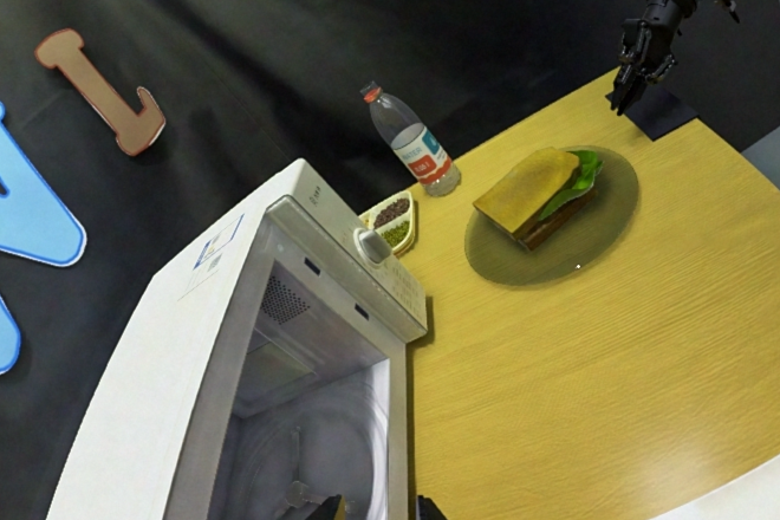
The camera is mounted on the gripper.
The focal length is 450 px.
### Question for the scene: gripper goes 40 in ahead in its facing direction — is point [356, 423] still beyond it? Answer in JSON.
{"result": false}

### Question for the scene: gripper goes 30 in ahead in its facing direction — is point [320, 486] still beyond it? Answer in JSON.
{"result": false}

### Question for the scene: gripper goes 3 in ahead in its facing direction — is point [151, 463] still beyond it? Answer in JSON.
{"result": true}

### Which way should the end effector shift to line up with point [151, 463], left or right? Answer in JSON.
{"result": "left"}

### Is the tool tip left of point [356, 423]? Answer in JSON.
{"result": false}

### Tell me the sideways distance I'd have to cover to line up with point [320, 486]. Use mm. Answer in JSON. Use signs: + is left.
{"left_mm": 79}

